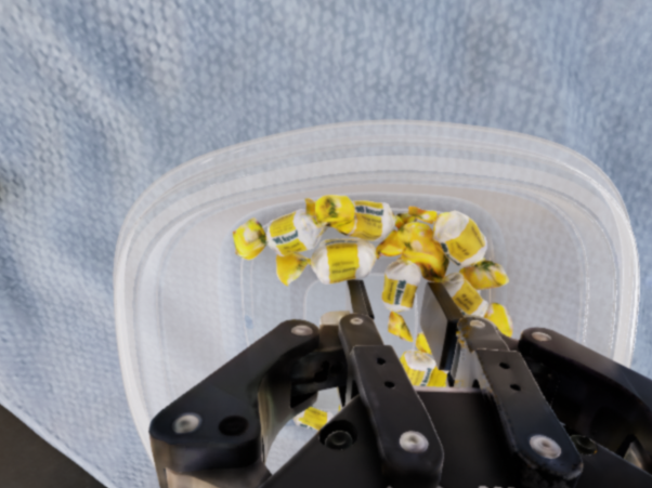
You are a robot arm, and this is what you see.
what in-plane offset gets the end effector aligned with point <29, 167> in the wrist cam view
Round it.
left: 15 cm / up: 6 cm
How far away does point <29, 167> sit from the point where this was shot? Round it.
16 cm
